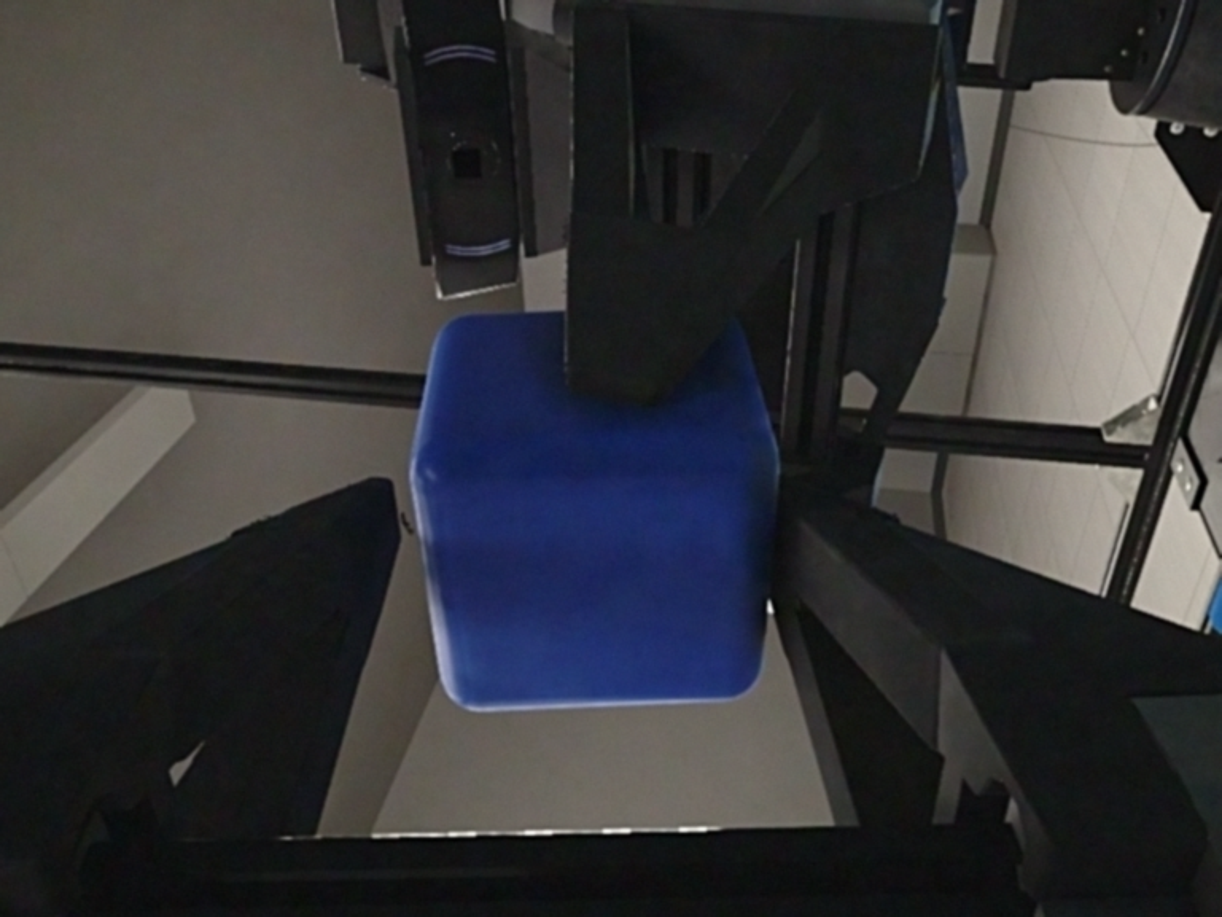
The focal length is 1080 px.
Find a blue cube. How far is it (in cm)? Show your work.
Location: (509, 467)
Edge pixels: (415, 515), (776, 499)
Size in pixels = √((776 − 415)² + (515 − 499)²) = 361 px
True size ≈ 4.4 cm
Distance = focal length × true size / size in pixels = 1080 × 4.4 / 361 = 13.2 cm
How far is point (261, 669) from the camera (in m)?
0.114
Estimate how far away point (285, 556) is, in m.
0.123
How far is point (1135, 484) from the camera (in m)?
0.740
